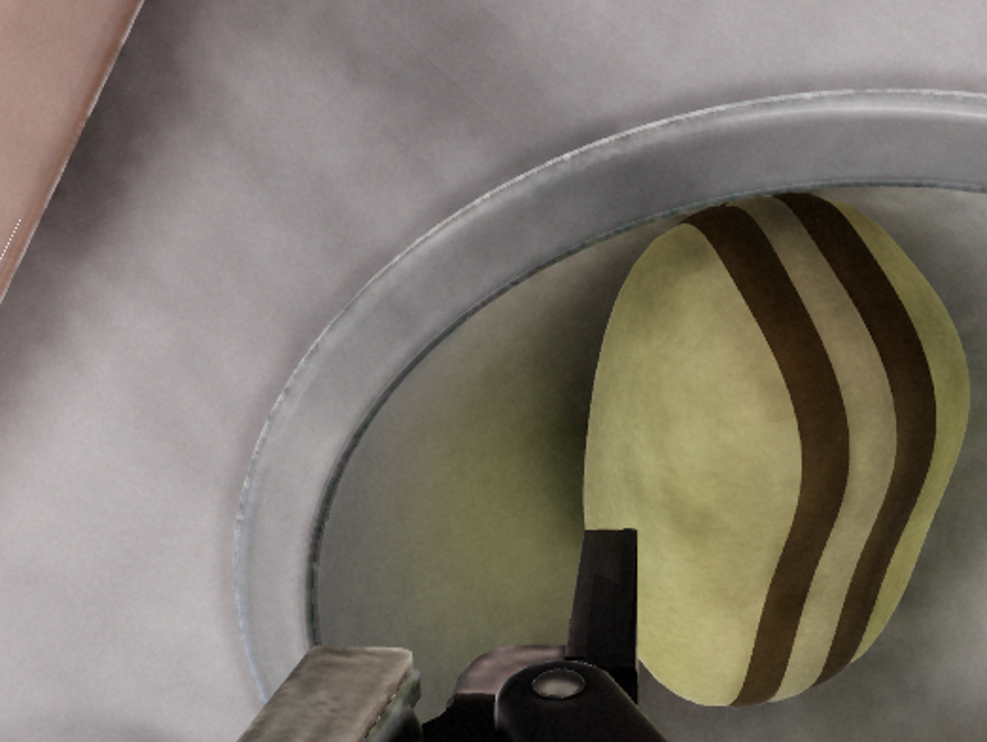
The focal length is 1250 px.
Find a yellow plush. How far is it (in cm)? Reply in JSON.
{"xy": [772, 430], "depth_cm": 15.9}
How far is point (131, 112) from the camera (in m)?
0.132
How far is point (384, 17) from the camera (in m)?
0.126
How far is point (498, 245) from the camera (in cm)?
13.8
